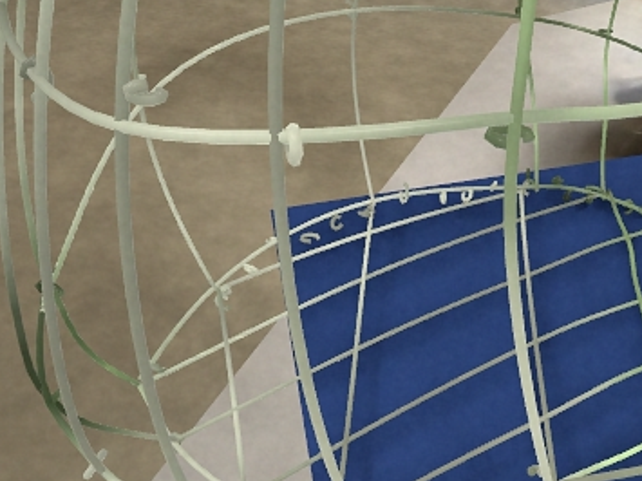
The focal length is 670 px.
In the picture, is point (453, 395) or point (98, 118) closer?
point (98, 118)

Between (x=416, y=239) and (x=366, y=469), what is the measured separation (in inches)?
4.98

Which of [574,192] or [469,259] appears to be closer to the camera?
[469,259]

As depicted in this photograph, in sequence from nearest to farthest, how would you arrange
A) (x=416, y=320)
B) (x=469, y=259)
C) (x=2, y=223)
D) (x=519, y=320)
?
(x=519, y=320), (x=2, y=223), (x=416, y=320), (x=469, y=259)

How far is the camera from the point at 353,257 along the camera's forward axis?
0.33m

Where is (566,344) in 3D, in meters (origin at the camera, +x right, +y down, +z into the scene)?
(0.105, 0.044, 0.273)

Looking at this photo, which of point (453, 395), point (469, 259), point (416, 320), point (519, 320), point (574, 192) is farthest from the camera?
point (574, 192)

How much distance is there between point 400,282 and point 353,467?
96 millimetres

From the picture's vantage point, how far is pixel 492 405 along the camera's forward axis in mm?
255

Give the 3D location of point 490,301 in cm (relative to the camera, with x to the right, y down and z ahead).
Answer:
(7.7, 2.7, 29.6)

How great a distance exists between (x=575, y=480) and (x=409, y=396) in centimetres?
12.6

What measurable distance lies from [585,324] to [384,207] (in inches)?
4.80

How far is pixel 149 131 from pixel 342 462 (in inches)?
6.43

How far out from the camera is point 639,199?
0.34 metres

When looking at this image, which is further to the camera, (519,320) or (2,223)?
(2,223)

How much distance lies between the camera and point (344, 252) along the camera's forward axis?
32.9cm

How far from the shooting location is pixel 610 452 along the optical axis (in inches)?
9.18

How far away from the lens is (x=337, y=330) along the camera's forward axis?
293 mm

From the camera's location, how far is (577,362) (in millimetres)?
265

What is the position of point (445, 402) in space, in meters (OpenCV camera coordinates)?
(0.049, 0.064, 0.259)

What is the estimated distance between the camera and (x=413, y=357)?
0.28 metres

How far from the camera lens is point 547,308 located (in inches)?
11.38
